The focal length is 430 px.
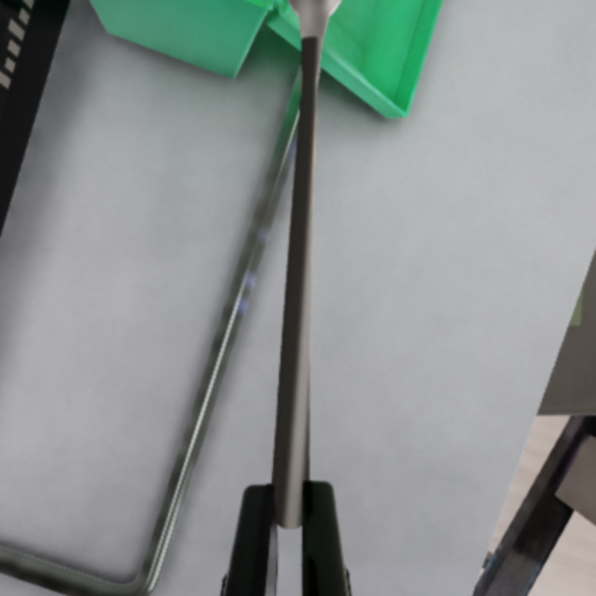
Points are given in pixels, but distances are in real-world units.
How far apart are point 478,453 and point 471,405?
0.081ft

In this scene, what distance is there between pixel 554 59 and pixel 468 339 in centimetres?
14.3

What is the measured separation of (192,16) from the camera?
0.177 m

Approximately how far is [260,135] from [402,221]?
0.082m

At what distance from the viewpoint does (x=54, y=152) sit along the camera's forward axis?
22.2 cm

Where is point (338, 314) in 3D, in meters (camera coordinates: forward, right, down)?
(0.214, 0.020, 0.009)

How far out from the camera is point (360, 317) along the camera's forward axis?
21.4cm

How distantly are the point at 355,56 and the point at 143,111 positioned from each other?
107 millimetres

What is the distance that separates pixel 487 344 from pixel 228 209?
0.145m

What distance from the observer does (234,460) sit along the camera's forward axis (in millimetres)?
213

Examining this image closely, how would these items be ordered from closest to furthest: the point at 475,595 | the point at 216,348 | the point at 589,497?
1. the point at 216,348
2. the point at 589,497
3. the point at 475,595

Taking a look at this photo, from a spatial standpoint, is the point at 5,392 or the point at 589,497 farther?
the point at 589,497

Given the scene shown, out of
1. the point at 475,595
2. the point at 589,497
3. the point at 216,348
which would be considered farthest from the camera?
the point at 475,595

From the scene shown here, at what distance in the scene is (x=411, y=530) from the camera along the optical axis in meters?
0.209

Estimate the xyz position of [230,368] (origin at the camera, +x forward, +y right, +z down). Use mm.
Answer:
(215, -34, 36)

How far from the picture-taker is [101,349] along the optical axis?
217mm

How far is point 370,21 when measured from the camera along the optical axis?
21.4cm

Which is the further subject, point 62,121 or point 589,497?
point 589,497

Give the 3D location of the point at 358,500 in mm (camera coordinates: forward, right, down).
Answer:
(211, 31, 103)

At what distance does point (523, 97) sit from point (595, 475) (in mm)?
659

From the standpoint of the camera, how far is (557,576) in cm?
77.7

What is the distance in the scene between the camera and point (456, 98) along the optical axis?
216 mm

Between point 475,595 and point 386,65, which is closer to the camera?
point 386,65
